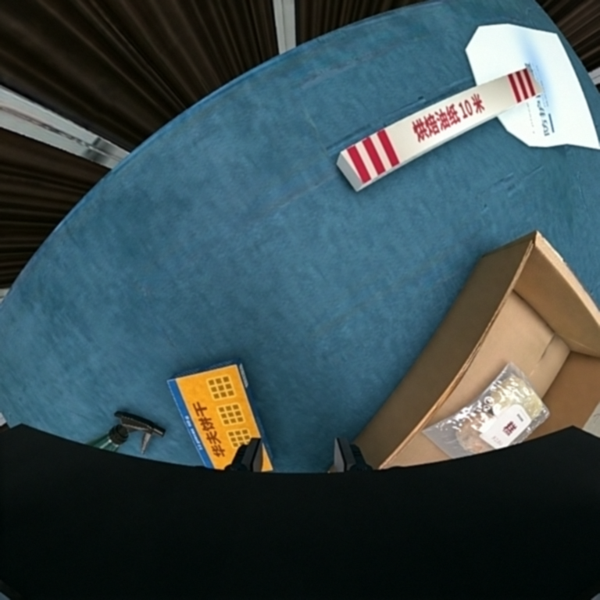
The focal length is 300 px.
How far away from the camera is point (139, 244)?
0.335 metres

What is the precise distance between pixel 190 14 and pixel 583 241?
721mm

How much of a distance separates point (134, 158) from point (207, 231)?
0.148m

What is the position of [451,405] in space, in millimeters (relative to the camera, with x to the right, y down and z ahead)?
(212, 148, 364)

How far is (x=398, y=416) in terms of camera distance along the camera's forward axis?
0.303 metres

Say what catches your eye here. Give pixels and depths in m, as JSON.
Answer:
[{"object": "green spray bottle", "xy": [113, 434], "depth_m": 0.350}, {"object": "clear snack bag", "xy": [497, 421], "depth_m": 0.325}]

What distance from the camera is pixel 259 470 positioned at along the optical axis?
0.161 meters

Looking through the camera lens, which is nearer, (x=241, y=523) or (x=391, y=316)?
(x=241, y=523)

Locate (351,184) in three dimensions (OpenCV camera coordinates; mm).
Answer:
(59, -131, 320)

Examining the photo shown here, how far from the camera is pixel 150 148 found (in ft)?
1.033

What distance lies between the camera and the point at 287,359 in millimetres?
357

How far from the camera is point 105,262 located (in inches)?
13.35

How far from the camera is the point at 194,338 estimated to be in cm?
35.4

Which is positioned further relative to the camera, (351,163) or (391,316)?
(391,316)

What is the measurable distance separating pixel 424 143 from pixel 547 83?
1.092 ft

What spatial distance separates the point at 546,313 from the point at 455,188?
0.715 ft

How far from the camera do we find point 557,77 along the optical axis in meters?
0.272

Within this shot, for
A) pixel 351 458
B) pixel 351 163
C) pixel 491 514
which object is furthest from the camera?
pixel 351 163
